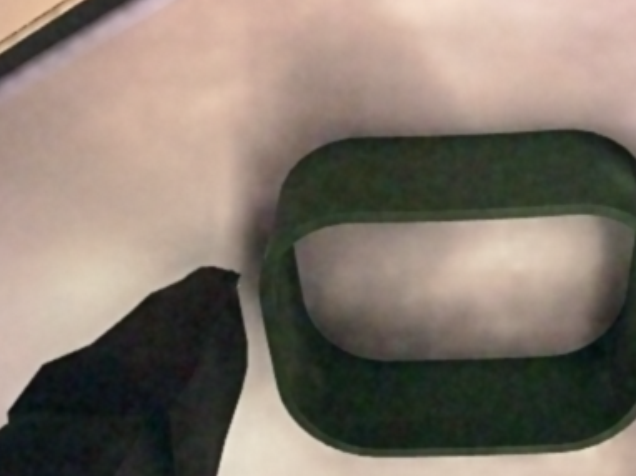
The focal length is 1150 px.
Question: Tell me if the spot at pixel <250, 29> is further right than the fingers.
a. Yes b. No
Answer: b. No

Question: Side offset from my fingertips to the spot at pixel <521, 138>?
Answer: Right 0.3 centimeters.

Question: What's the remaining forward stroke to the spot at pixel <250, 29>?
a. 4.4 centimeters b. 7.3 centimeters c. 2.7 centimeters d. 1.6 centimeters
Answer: d. 1.6 centimeters

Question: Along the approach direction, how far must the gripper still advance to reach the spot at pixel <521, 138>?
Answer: 1.1 centimeters.

